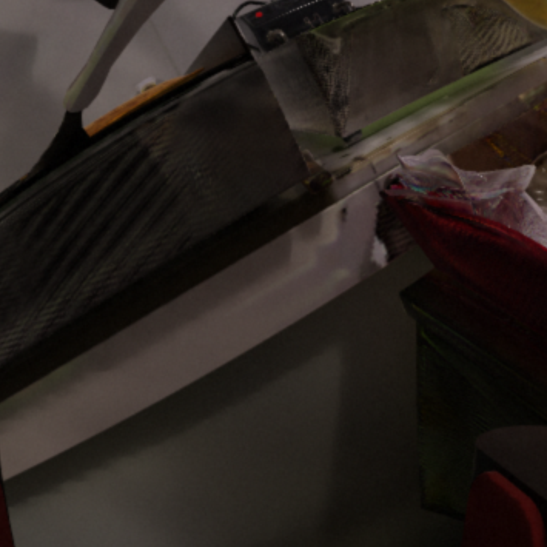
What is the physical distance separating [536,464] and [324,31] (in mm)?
362

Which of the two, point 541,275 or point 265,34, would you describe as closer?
point 541,275

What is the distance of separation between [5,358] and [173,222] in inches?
6.26

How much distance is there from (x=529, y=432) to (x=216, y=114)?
232 mm

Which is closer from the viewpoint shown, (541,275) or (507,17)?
(541,275)

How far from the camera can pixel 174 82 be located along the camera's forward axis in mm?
372

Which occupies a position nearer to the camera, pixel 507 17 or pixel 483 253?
pixel 483 253

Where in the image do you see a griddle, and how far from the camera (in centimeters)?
[37,251], 24.6 centimeters

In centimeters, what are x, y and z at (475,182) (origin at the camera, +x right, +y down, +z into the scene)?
(13.5, -5.9, 26.4)

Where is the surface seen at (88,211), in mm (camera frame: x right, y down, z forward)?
(-113, -38, 248)

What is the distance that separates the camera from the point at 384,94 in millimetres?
366

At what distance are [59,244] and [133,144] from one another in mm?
79

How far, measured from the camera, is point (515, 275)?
23.4cm

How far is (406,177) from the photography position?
0.296m

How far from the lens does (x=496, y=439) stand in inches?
3.25

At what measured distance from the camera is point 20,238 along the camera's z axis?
239 millimetres

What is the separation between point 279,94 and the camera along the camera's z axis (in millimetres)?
484

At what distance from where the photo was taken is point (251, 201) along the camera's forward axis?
0.281 metres
